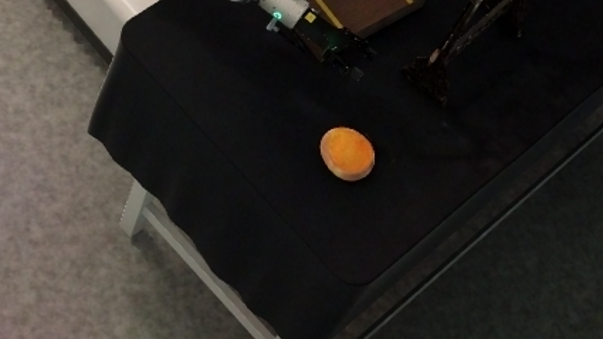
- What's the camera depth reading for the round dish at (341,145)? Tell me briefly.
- Estimated at 2.49 metres.
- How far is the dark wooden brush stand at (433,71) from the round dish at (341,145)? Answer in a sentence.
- My estimate is 0.22 metres.
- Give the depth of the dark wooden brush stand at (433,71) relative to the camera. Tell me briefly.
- About 2.53 metres.
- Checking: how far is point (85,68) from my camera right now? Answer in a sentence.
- I'd estimate 3.29 metres.
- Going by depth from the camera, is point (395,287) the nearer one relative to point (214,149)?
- No.
